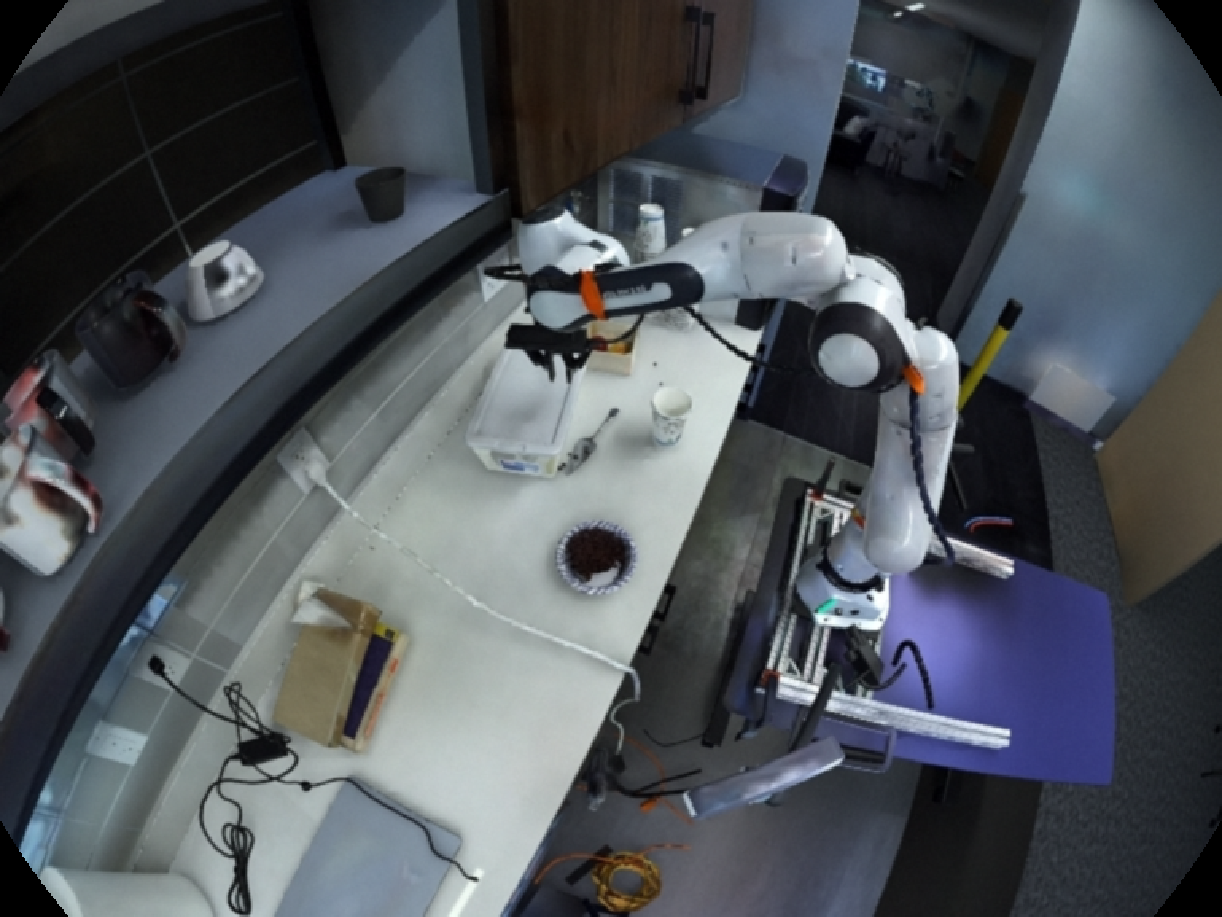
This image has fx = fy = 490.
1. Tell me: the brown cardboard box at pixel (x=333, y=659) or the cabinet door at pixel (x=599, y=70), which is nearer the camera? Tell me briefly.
The cabinet door, it seems.
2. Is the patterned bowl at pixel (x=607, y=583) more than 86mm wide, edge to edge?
yes
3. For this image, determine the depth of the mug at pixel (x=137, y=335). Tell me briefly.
Close to 249mm.
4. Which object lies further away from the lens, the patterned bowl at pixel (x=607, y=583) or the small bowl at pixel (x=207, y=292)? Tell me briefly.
Farther: the patterned bowl
